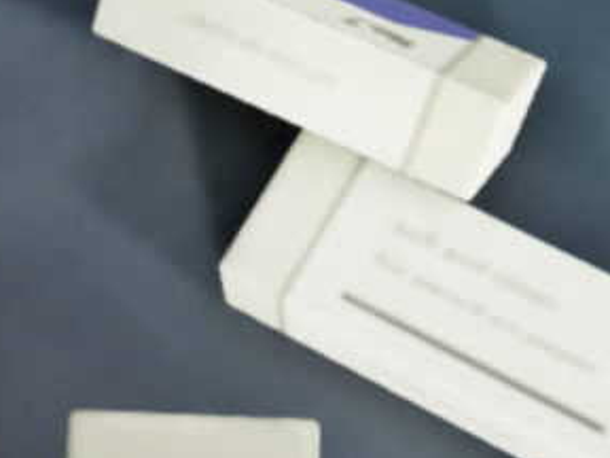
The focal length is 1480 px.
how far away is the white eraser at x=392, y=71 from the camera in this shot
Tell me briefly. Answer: Around 139 millimetres.
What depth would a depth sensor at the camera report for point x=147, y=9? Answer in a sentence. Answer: It's 145 millimetres away.
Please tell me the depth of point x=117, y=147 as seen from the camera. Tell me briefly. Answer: Approximately 157 millimetres.
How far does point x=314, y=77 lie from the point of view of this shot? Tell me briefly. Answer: Maybe 141 millimetres.
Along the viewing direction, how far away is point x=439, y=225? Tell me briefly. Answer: Roughly 141 millimetres.
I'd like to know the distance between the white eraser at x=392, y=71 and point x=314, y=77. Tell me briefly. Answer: Roughly 8 millimetres in a straight line.
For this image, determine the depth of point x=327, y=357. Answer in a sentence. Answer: The depth is 148 millimetres.
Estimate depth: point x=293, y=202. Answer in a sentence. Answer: I'd estimate 142 millimetres.
